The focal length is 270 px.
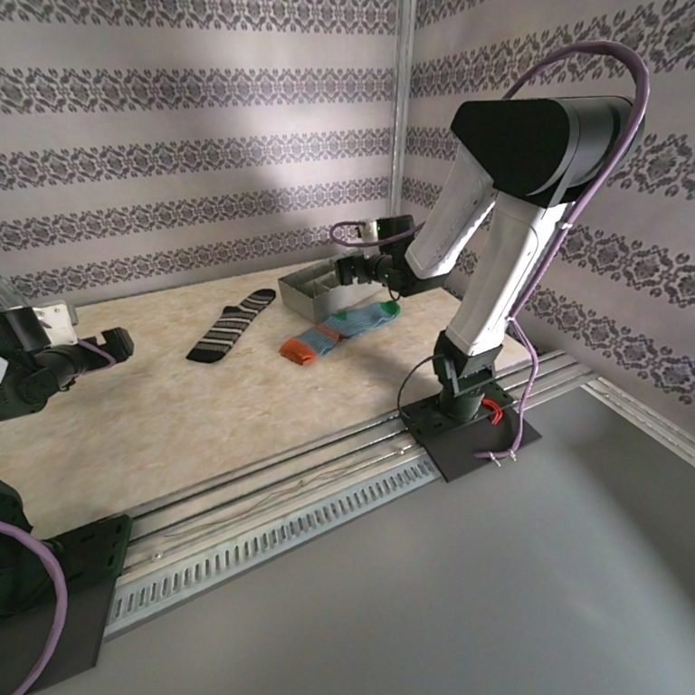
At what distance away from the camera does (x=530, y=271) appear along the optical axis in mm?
289

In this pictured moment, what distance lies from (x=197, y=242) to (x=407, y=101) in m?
0.778

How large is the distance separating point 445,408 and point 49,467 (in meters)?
0.649

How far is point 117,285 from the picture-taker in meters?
0.856

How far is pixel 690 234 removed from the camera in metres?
0.385

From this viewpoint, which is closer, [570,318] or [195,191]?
[570,318]

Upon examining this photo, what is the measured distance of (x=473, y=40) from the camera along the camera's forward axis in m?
0.594

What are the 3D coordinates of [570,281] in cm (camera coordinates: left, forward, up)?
(-45.0, 54.7, 13.2)

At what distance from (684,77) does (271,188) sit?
86.3 centimetres

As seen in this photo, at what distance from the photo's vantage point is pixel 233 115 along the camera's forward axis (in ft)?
2.391

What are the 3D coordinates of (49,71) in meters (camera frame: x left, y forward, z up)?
(0.636, 0.579, 0.590)

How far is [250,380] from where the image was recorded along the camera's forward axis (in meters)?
0.563

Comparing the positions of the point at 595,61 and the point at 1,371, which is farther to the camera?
the point at 595,61

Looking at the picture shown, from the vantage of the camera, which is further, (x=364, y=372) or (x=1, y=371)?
(x=364, y=372)

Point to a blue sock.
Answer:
(328, 334)

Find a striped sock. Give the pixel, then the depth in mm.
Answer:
(205, 349), 629 mm

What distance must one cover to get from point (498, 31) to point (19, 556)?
3.584 feet

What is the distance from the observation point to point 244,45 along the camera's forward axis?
2.171ft

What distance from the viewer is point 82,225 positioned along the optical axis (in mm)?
744
